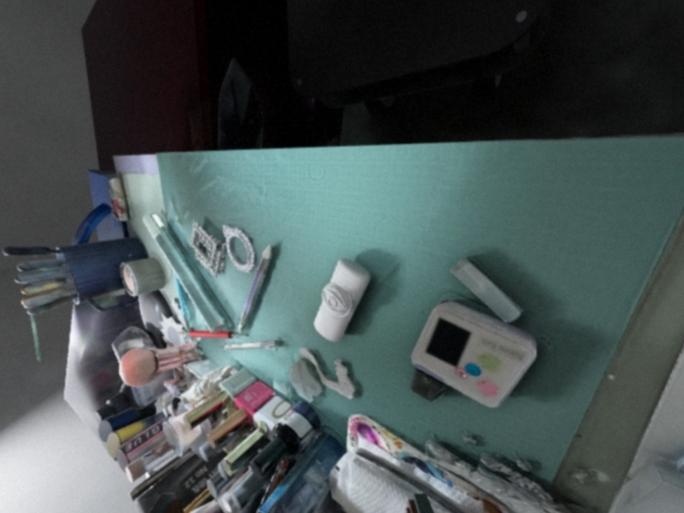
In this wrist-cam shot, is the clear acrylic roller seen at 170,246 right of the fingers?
Nope

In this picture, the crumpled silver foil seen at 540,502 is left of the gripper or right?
Right

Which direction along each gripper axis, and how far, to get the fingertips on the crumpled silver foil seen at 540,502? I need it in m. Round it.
Right 0.13m, down 0.06m, forward 0.04m

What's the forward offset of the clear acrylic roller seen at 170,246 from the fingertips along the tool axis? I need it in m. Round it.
Around 0.26m

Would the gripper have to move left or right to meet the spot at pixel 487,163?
Right

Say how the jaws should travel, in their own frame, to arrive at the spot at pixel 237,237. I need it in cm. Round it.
Left 8cm, up 8cm, forward 19cm

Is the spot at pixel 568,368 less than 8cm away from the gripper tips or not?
Nope

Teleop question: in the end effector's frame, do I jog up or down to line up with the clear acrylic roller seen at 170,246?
Up

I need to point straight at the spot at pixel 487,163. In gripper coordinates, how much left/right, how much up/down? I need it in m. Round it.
Right 0.09m, up 0.13m

